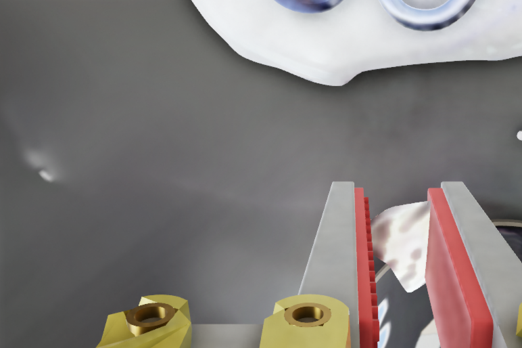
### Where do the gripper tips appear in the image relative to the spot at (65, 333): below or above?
above

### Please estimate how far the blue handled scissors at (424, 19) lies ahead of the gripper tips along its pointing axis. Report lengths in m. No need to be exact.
0.03

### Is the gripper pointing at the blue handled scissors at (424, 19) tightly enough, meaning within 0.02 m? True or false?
false

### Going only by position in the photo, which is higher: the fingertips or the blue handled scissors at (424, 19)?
the blue handled scissors at (424, 19)

